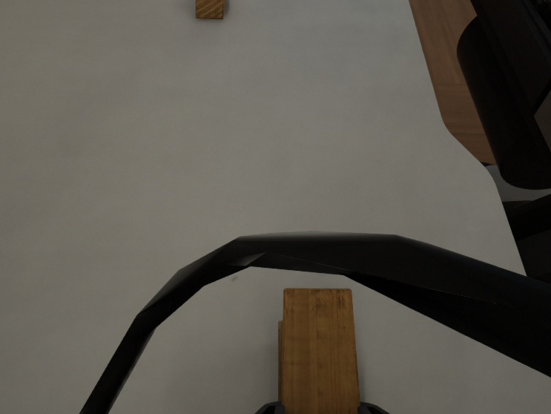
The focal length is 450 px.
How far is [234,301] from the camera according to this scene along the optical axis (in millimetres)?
250

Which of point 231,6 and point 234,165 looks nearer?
point 234,165

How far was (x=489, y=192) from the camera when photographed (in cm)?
29.3

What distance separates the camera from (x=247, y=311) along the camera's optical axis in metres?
0.247

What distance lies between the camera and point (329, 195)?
0.292 m

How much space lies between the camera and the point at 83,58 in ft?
1.223

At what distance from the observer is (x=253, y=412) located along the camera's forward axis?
0.713 feet

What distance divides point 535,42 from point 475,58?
0.492ft

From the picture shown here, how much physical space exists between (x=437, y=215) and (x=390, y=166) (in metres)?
0.047

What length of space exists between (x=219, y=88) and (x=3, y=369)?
0.231 m

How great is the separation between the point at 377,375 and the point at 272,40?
286 millimetres

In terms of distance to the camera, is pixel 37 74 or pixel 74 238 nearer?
pixel 74 238

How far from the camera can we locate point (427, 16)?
5.682ft

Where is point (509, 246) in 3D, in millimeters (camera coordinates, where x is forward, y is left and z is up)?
(269, -143, -24)

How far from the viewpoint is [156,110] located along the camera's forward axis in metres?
0.337

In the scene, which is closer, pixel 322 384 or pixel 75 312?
pixel 322 384

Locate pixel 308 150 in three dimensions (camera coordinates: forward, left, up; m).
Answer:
(0.314, -0.024, 0.039)
